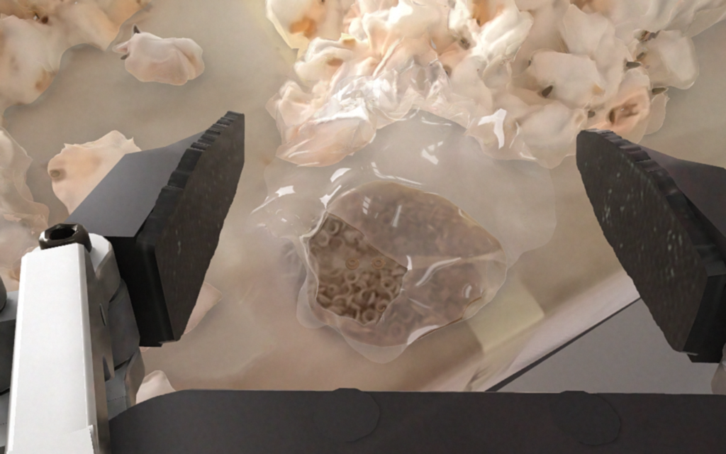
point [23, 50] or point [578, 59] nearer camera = point [578, 59]
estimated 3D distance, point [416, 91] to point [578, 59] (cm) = 11.7
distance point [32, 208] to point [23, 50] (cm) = 12.4
